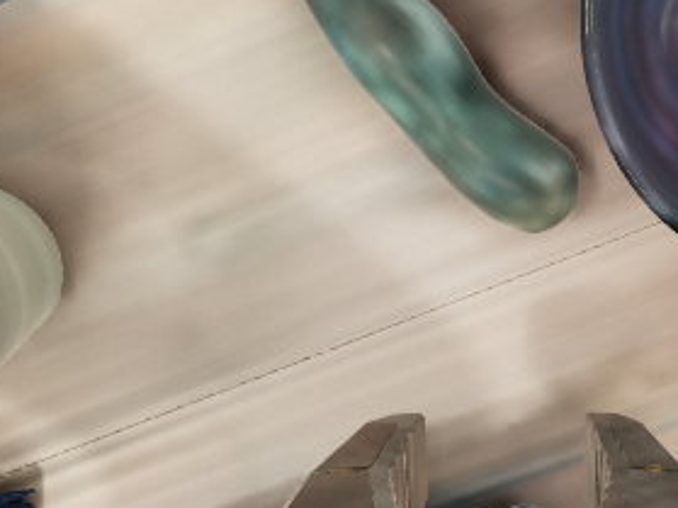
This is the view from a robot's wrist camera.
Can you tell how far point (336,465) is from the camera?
Roughly 153mm.
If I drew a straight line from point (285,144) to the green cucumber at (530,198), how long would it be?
It's about 93mm.
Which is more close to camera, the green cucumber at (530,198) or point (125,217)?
It looks like the green cucumber at (530,198) is nearer.
